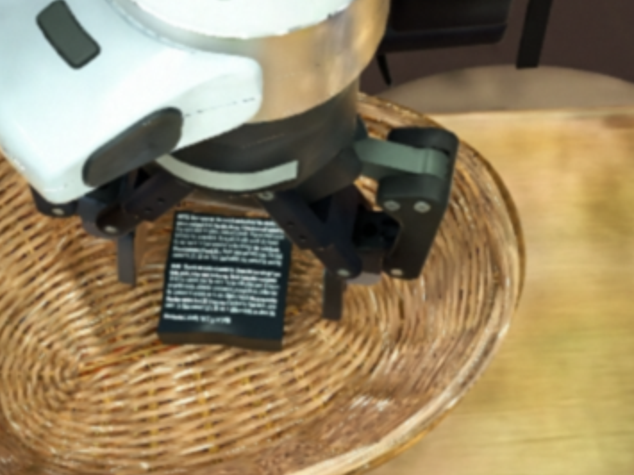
How much distance separates the camera from pixel (x=579, y=361) (millimeters)? Leave out the unit. -> 951
Depth-wise, pixel (x=202, y=90) or the small black packet seen at (x=200, y=291): which comes first? -> pixel (x=202, y=90)
How far is it from the small black packet seen at (x=200, y=291) over to pixel (x=202, y=90) (millimeters)? Leave out the unit. -> 212
